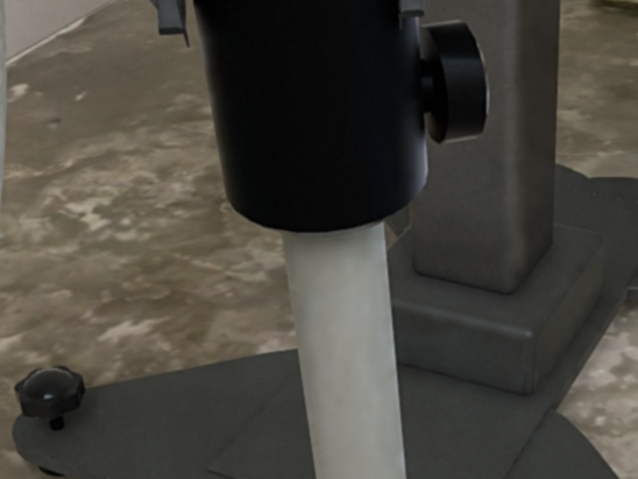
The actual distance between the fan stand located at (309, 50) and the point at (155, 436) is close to 1007 mm.
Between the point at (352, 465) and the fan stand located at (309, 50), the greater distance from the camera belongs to the point at (352, 465).
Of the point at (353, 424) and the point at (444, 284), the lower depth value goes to the point at (353, 424).
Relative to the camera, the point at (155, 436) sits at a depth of 1250 mm.
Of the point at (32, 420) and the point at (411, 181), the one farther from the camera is the point at (32, 420).
